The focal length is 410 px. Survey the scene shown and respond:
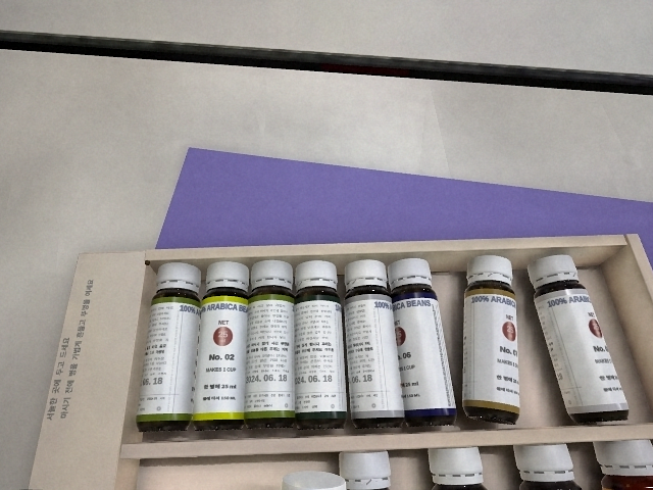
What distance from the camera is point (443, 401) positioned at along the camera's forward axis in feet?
0.593

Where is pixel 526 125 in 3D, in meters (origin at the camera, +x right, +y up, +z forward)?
(0.134, 0.080, 0.280)

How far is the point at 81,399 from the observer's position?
175 mm

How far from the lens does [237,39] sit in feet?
1.008

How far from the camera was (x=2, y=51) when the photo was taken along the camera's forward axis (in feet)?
0.977

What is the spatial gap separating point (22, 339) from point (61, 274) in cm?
3.8

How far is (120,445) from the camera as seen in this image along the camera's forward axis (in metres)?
0.169

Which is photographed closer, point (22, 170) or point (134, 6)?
point (22, 170)

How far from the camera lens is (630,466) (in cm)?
17.5

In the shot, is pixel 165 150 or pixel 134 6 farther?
pixel 134 6

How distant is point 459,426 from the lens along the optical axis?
0.199m

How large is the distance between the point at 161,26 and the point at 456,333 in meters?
0.304

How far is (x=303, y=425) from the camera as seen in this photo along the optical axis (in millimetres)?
178

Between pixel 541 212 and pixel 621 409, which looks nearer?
pixel 621 409

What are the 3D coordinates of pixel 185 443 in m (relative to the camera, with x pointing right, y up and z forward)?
(-0.059, -0.083, 0.171)

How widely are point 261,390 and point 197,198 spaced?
4.94 inches

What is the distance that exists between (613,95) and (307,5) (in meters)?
0.233

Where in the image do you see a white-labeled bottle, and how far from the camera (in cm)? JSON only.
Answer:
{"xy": [171, 355], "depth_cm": 18.5}
